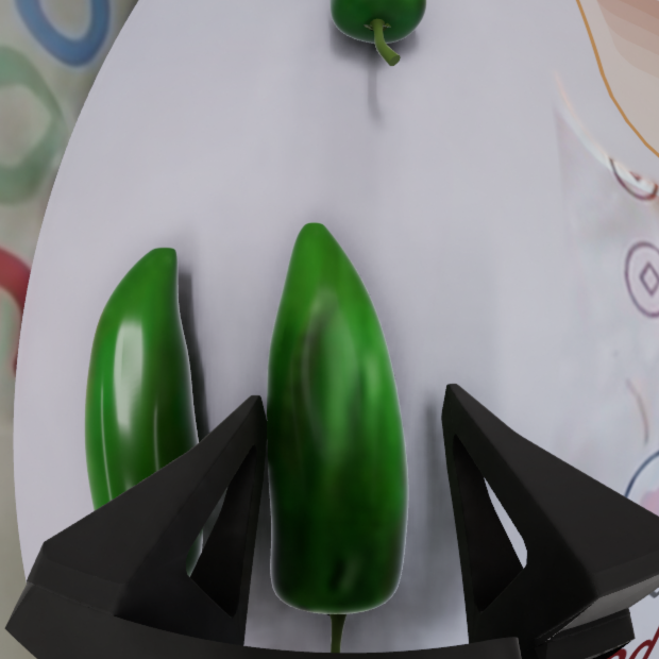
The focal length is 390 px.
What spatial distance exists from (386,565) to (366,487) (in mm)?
29

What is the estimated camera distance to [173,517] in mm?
57

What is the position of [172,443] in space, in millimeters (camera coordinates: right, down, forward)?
(-47, 35, 108)

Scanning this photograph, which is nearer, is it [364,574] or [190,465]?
[190,465]

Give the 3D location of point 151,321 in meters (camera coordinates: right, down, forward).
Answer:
(-0.054, -0.002, 0.110)

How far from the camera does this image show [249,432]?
9.8 cm

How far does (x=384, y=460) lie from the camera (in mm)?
101

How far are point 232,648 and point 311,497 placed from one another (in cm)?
6.4

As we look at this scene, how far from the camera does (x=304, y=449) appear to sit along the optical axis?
10.0cm

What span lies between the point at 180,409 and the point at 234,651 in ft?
0.283

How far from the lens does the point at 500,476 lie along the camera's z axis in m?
0.066

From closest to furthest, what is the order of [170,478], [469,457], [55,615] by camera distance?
[55,615], [170,478], [469,457]

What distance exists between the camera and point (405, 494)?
0.106m

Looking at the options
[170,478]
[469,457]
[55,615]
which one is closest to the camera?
[55,615]

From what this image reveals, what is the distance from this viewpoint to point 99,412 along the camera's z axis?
0.100 metres

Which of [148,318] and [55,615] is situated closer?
[55,615]

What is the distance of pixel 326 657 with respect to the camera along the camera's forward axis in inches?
1.33

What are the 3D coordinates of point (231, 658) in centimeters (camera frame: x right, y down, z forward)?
(-1.2, 3.9, 3.4)

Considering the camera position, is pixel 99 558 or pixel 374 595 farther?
pixel 374 595

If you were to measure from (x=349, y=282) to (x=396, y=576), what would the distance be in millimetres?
92

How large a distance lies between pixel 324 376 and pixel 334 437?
1.6 cm

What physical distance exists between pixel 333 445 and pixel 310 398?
0.046 ft

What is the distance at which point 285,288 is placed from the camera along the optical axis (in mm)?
112
